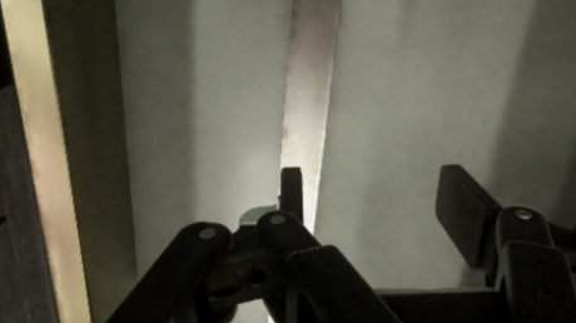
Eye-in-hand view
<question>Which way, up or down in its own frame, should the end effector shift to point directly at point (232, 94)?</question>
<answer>Up.</answer>
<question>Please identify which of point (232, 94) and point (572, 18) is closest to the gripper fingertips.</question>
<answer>Point (232, 94).</answer>
